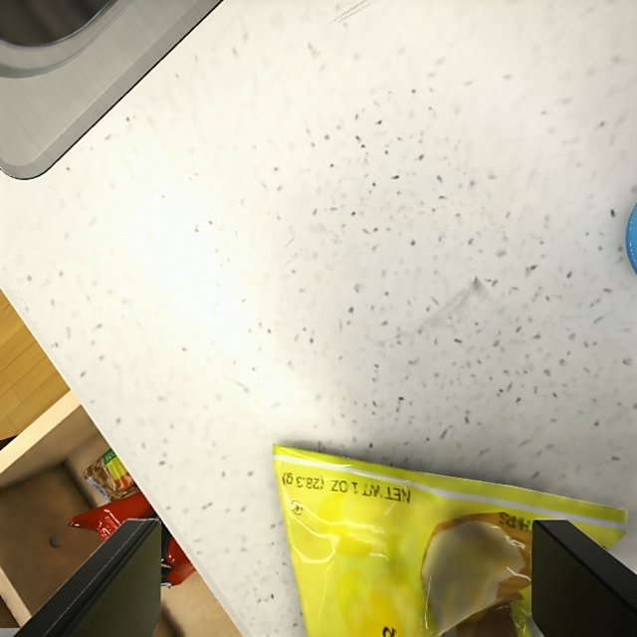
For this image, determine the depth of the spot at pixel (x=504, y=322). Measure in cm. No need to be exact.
17
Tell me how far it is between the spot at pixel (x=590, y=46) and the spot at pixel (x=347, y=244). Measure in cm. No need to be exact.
13
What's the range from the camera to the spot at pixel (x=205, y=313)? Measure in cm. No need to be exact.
19
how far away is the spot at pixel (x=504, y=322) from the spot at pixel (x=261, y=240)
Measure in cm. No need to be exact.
11
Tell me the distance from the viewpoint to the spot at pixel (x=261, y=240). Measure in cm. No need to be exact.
19
